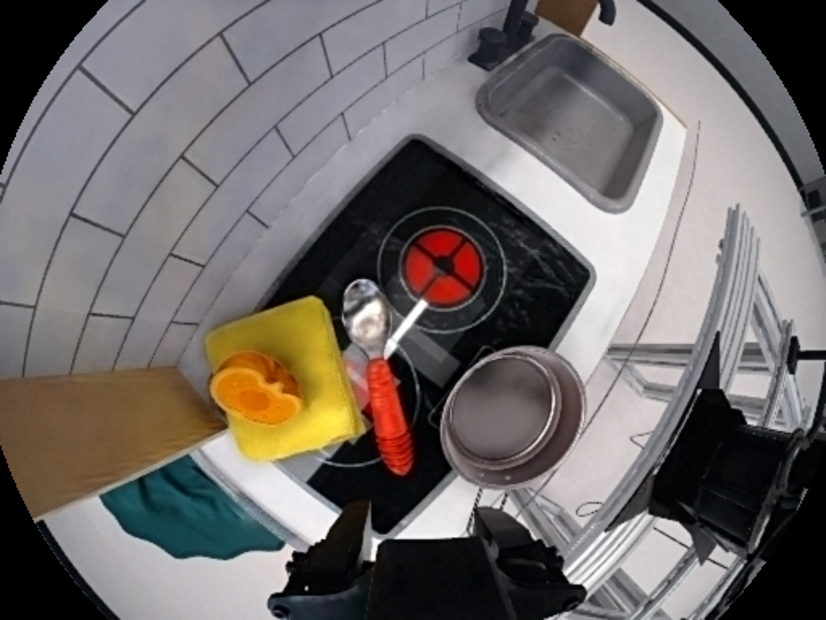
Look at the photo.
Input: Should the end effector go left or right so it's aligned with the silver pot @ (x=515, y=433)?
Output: right
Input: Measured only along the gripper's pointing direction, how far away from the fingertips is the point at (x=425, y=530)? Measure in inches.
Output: around 3.1 inches
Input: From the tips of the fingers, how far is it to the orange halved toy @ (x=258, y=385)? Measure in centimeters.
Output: around 11.4 centimeters
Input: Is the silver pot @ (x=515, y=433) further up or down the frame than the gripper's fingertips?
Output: up
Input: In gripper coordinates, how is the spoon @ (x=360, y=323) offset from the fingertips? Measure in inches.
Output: 1.6 inches to the left, then 3.8 inches up, then 2.9 inches forward
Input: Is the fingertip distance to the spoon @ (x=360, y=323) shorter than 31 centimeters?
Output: yes
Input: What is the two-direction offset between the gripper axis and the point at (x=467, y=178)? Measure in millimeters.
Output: 36 millimeters to the right, then 206 millimeters up
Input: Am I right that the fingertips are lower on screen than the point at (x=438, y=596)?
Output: no
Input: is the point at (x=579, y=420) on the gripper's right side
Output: yes
